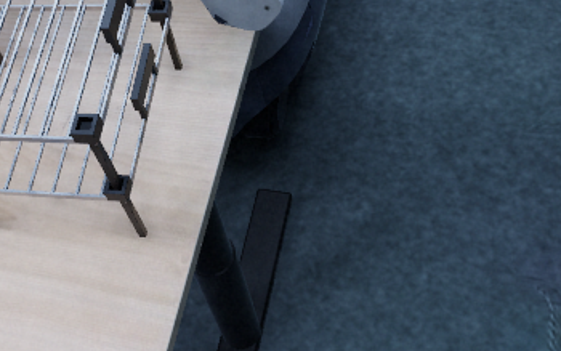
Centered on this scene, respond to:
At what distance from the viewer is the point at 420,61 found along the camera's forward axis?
1422 mm

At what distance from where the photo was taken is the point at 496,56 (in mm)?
1413

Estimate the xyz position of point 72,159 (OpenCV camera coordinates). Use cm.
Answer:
(-18.1, -1.4, 64.1)

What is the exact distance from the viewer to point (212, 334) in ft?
3.886

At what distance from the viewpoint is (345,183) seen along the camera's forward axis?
4.279 ft

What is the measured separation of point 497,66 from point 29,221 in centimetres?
101.3

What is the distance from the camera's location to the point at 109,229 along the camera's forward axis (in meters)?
0.603

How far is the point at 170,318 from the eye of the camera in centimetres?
56.2

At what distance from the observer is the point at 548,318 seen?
1.163 metres

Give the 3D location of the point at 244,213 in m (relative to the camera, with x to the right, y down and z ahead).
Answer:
(-0.064, 0.066, 1.289)

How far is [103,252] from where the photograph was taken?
59.3cm

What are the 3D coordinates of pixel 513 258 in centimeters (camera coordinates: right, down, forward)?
(35.3, 12.8, 121.4)

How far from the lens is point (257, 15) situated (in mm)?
530
